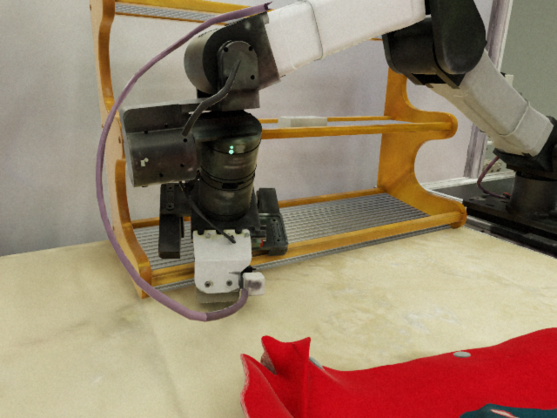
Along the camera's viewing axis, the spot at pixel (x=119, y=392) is 28.8 centimetres out.
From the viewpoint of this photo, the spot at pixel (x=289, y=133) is 48.0 centimetres away.
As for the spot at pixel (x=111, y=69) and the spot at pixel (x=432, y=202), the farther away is the spot at pixel (x=432, y=202).
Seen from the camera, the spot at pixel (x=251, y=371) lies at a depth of 23.1 centimetres.
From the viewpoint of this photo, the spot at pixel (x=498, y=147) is 59.0 centimetres away.
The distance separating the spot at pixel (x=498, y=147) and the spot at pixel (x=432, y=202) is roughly 13.0 centimetres.
